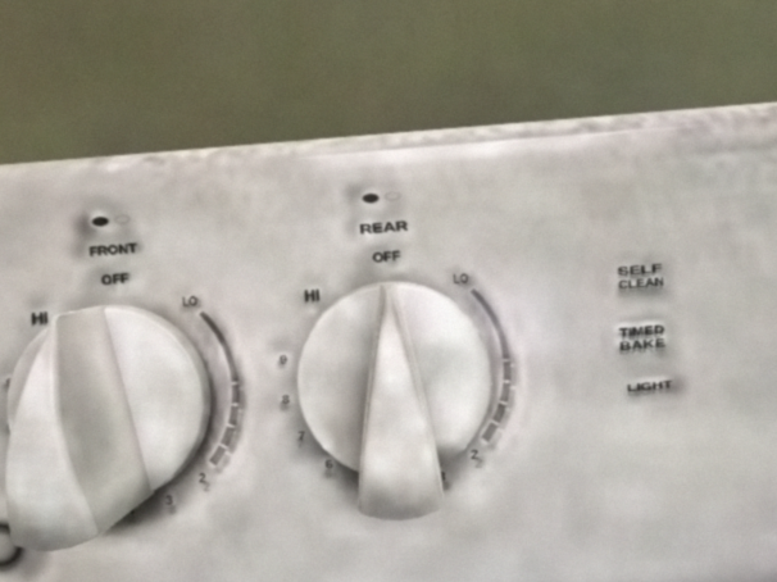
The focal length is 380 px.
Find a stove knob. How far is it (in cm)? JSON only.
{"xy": [140, 398], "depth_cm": 9.5}
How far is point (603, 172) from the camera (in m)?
0.103
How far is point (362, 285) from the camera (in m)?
0.103
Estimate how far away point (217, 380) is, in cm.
10.2
